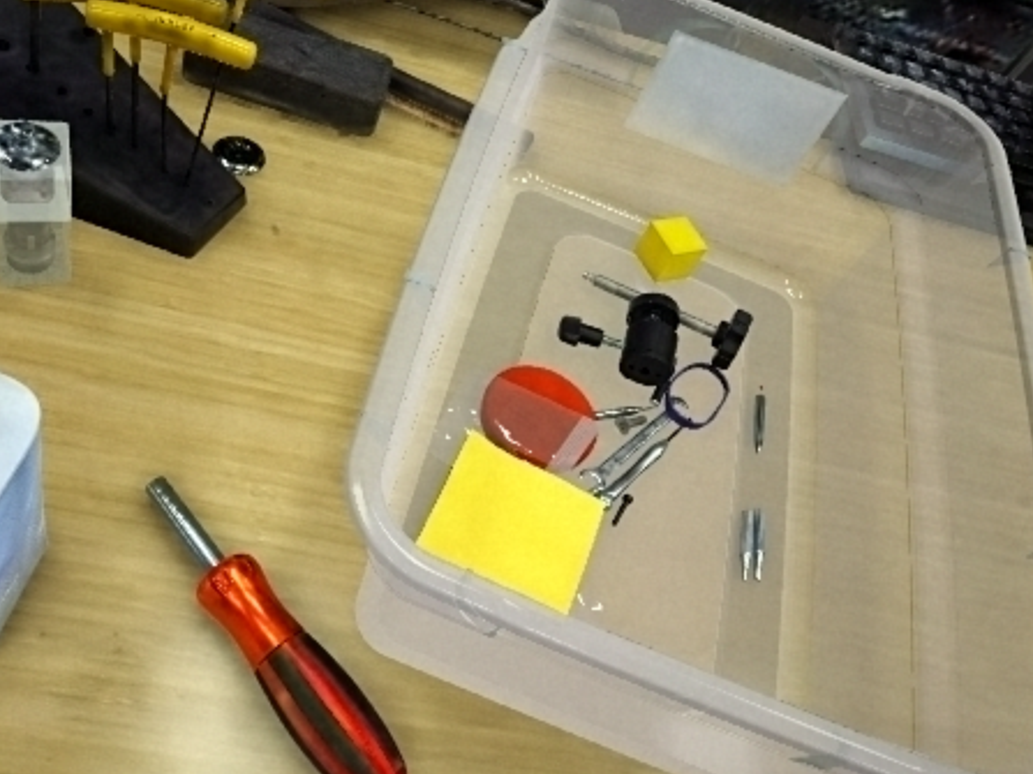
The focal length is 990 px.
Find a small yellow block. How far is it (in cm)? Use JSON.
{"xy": [655, 248], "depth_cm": 59.8}
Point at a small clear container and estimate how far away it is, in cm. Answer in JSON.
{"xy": [15, 188], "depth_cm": 43.7}
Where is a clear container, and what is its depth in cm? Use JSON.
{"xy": [895, 479], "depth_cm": 47.3}
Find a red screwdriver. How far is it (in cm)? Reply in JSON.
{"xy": [313, 719], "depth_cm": 37.8}
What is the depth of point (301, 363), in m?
0.509
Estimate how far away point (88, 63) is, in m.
0.551
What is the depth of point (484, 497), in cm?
47.3
